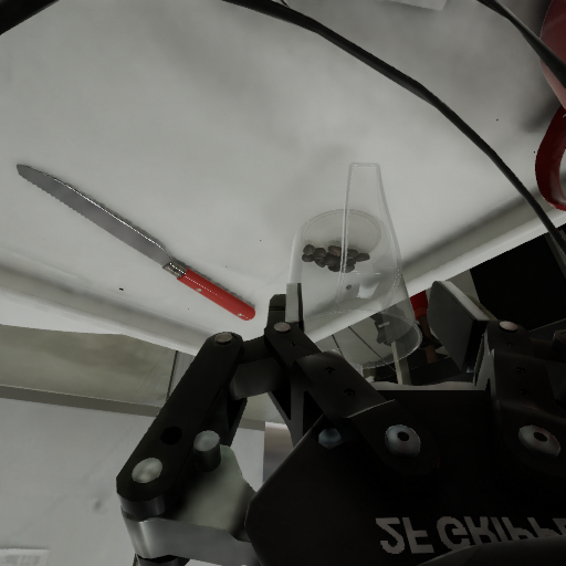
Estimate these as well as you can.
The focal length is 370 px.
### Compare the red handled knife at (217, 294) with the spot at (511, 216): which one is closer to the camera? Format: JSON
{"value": "spot at (511, 216)"}

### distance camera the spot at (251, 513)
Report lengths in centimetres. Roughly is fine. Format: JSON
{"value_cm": 7}

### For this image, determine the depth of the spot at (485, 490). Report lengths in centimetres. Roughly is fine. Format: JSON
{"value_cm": 7}

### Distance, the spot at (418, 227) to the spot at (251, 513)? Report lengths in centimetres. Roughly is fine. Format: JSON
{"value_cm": 23}

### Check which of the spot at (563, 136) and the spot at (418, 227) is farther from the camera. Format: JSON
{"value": "spot at (418, 227)"}

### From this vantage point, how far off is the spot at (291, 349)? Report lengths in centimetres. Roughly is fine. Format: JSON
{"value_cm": 11}

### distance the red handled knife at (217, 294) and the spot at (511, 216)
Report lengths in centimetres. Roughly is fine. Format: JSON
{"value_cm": 22}

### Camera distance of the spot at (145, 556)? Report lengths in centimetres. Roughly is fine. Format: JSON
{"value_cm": 7}

